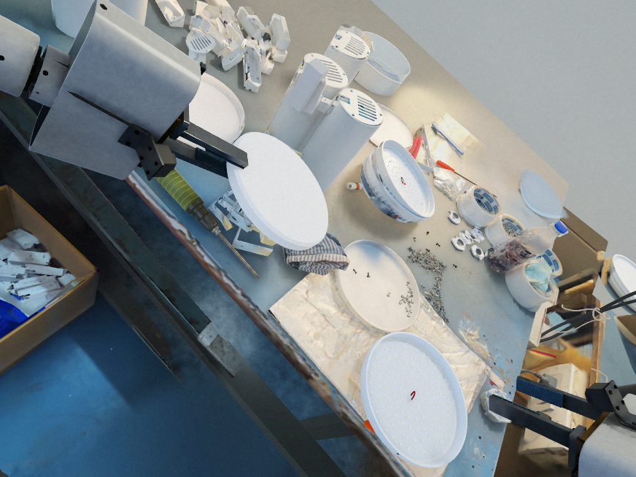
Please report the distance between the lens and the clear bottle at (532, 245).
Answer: 30.5in
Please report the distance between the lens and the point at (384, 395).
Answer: 20.4in
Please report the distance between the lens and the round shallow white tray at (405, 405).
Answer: 20.8in
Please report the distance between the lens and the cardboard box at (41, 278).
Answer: 38.2in
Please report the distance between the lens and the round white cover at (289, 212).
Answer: 17.6in
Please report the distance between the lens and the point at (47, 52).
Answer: 10.2in
